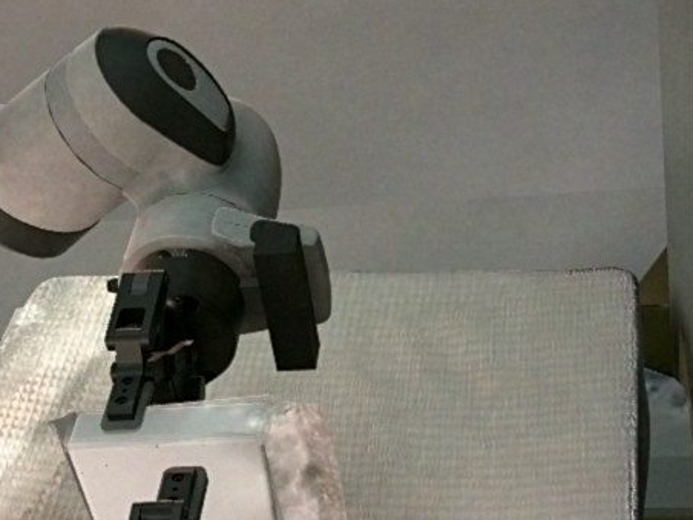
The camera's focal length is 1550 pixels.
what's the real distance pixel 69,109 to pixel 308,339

0.205 m

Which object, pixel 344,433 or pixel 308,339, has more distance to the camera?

pixel 344,433

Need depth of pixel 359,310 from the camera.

1.376 m

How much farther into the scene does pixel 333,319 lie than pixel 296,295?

0.440 m

